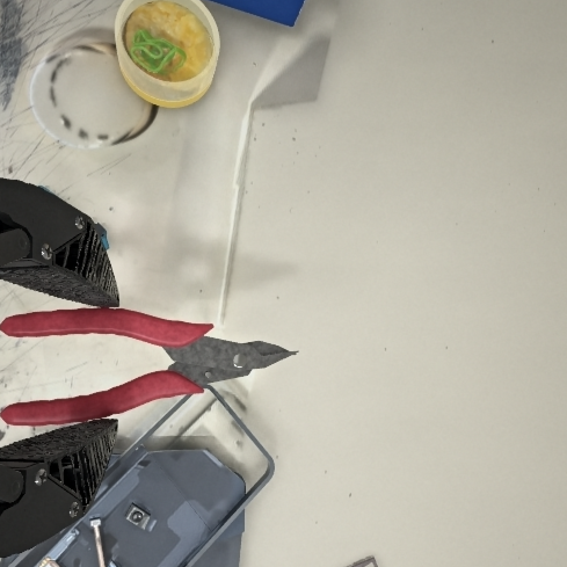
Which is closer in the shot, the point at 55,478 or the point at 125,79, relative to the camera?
the point at 55,478

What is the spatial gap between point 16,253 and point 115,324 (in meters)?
0.081

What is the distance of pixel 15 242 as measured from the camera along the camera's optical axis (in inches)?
4.30

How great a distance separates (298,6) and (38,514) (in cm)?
33.3

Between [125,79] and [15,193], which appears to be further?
[125,79]

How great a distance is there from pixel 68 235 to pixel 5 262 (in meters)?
0.034

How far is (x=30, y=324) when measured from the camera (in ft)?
0.568

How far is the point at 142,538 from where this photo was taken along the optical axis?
0.783 feet

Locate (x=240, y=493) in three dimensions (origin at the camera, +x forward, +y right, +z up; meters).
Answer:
(0.264, -0.031, -0.145)

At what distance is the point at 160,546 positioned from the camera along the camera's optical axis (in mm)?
241

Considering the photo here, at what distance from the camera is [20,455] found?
117mm

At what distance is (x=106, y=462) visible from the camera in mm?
155

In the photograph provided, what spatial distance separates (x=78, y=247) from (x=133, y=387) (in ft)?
0.245

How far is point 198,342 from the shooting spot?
19.8 centimetres

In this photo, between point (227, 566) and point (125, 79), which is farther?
point (125, 79)

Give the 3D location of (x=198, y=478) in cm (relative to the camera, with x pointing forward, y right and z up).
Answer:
(25.6, -5.9, -13.2)

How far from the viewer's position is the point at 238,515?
26.1cm
